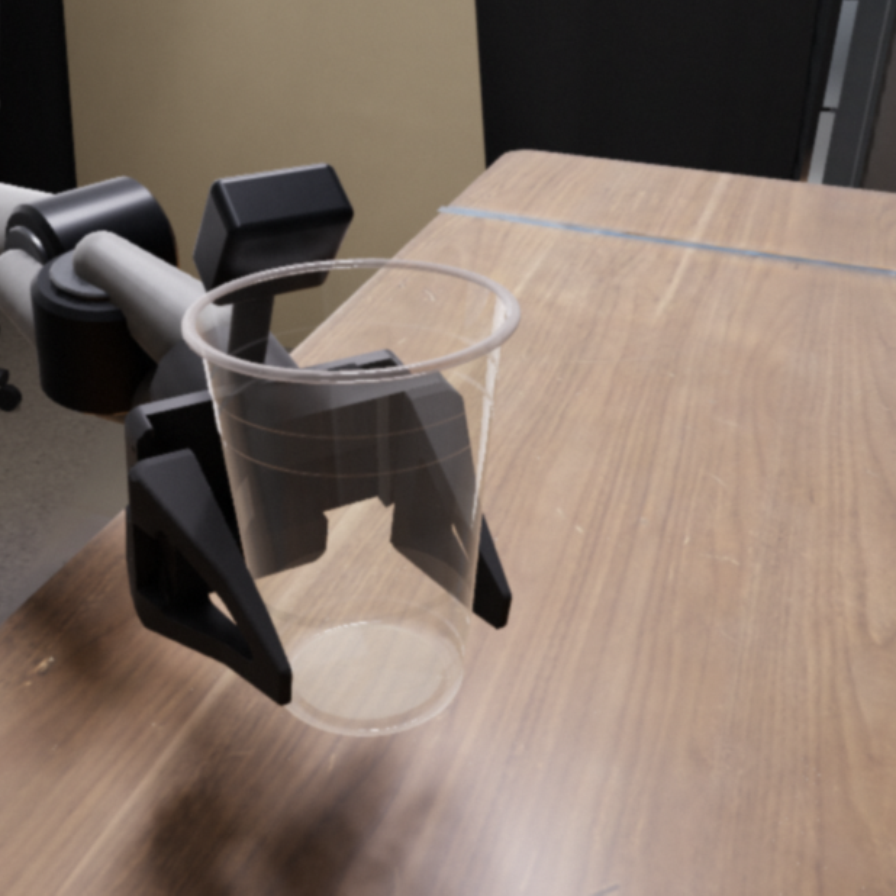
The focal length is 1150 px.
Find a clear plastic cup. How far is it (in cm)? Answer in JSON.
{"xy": [374, 486], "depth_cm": 29.8}
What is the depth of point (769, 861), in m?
0.408
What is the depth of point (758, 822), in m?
0.424
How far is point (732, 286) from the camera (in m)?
0.879
